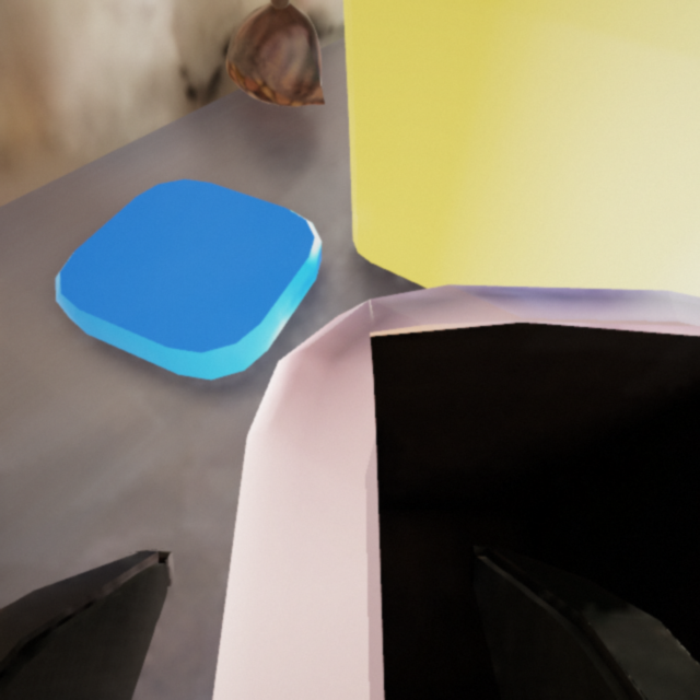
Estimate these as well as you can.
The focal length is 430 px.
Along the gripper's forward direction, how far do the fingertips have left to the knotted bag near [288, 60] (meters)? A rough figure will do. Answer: 0.25m
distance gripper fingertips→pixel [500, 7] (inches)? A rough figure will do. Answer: 6in
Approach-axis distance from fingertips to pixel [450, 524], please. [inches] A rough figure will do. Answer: 3in
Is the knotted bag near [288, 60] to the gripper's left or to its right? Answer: left
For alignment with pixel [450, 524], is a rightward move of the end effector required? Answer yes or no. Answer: yes
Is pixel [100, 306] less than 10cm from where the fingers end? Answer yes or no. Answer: no
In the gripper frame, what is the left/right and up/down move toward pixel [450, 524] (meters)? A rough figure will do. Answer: right: 0.04m, down: 0.05m
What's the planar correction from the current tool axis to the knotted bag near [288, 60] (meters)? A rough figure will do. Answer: left: 0.04m, up: 0.18m
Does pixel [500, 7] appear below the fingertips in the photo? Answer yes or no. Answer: no
